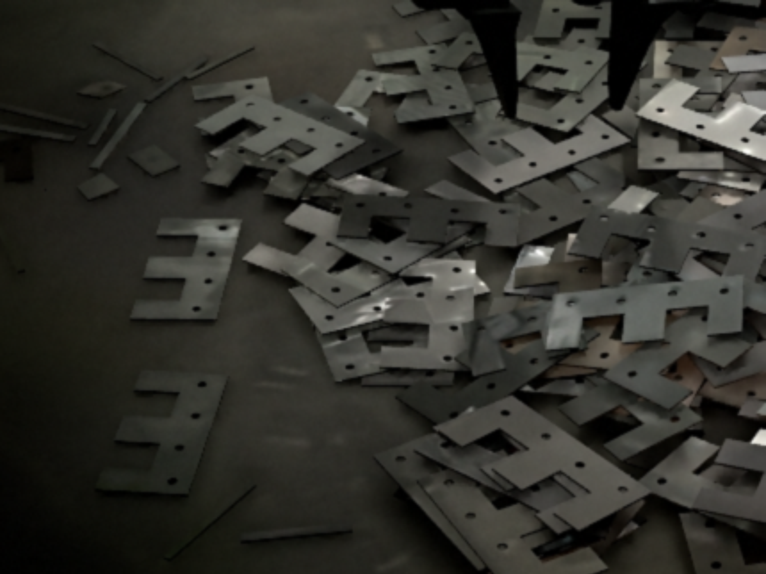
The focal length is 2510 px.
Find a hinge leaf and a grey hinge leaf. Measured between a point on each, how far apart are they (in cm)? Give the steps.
Hinge leaf: at (264, 139), depth ≈ 152.5 cm
Grey hinge leaf: at (351, 223), depth ≈ 143.5 cm
Difference across the image ≈ 7.5 cm
Depth difference = 152.5 - 143.5 = 9.0 cm
Distance = √(difference across the image² + depth difference²) = √(7.5² + 9.0²) = 11.7 cm
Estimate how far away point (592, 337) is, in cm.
131.8
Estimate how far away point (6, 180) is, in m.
1.53
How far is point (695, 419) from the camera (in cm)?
125.1
